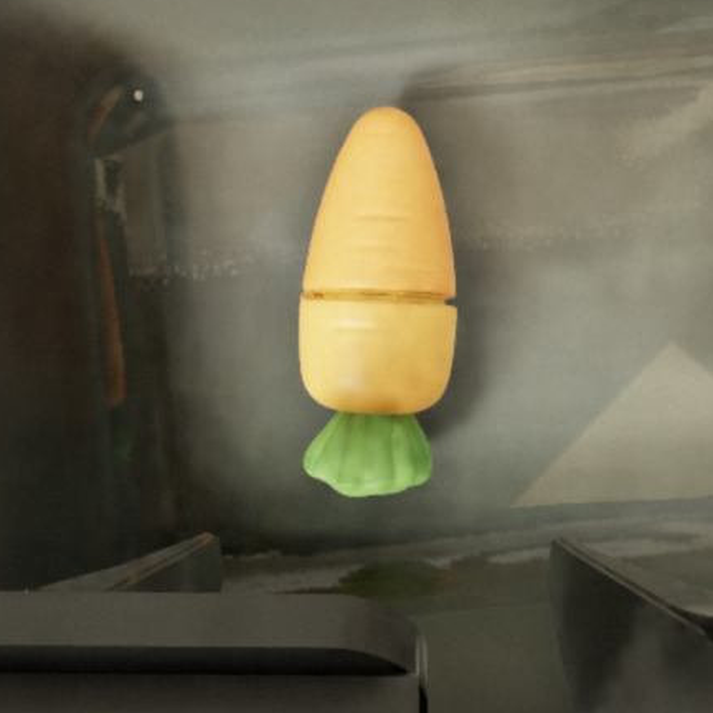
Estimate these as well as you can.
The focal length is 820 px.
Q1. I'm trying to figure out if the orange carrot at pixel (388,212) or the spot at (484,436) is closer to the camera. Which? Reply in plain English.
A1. The closer one is the orange carrot at pixel (388,212).

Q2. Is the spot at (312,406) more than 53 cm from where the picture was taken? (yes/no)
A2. no

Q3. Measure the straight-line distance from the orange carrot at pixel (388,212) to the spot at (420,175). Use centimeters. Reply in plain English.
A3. ~1.3 cm

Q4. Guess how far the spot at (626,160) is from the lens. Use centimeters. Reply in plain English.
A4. About 21.0 cm from the camera.

